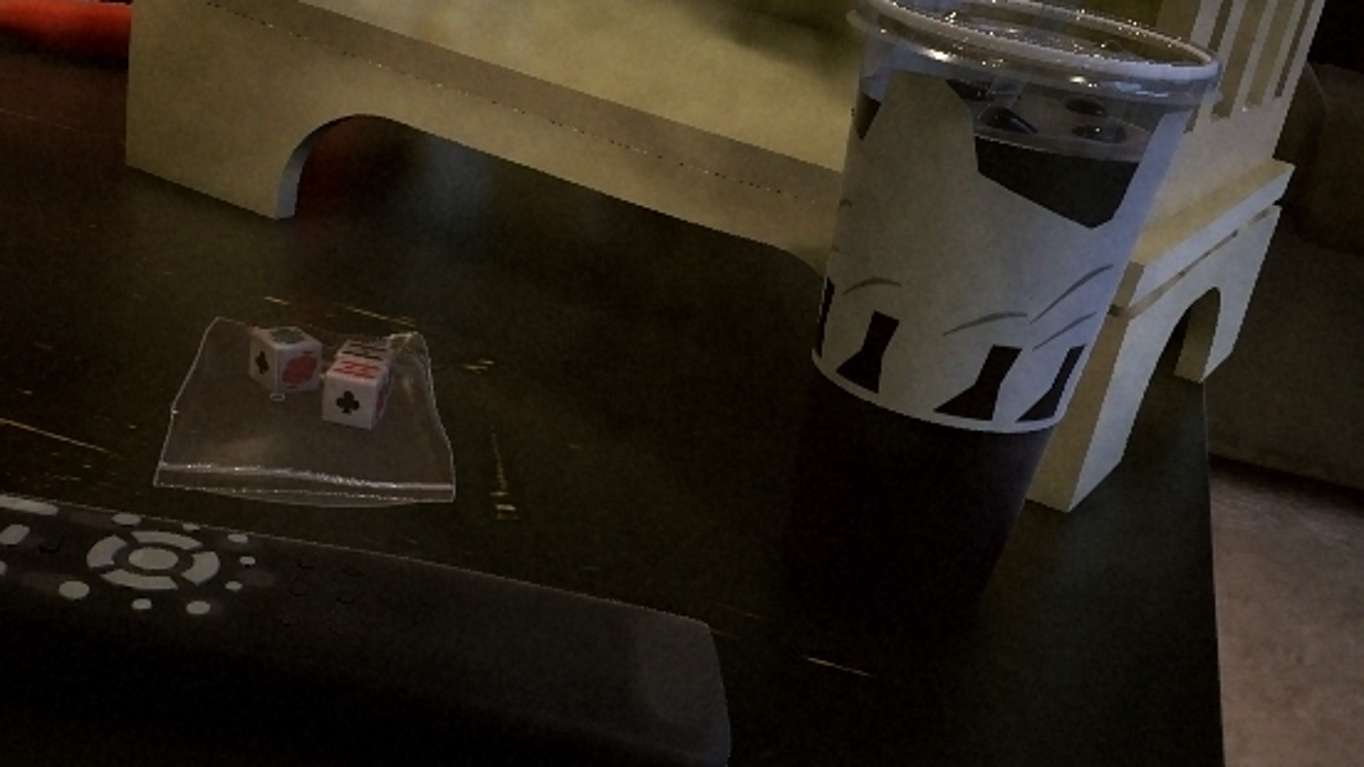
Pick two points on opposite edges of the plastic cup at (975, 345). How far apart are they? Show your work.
Actual size ≈ 7.0 cm
Edges: (819, 311), (1081, 368)
Size in the image = √((1081 - 819)² + (368 - 311)²) = 268 px
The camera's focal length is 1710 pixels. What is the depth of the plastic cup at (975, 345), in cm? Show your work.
Depth = focal length · actual size / size in the image = 1710 · 7.0 / 268 = 44.7 cm
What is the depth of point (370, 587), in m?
0.37
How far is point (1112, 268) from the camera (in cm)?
42.7
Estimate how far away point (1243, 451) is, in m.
1.77
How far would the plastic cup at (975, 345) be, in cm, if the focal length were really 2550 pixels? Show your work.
Depth = focal length · actual size / size in the image = 2550 · 7.0 / 268 = 66.6 cm
